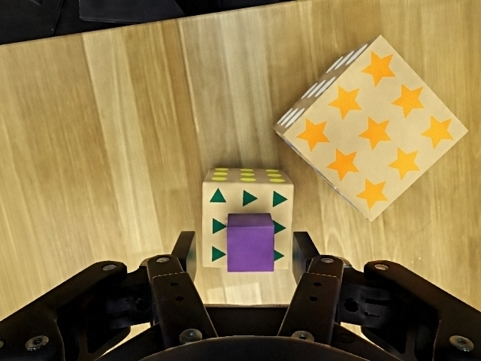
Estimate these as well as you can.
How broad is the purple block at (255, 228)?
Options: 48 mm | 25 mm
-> 25 mm
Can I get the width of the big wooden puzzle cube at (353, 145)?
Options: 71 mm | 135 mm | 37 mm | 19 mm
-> 71 mm
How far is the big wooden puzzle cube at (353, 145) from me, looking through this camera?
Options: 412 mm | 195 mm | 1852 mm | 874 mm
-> 195 mm
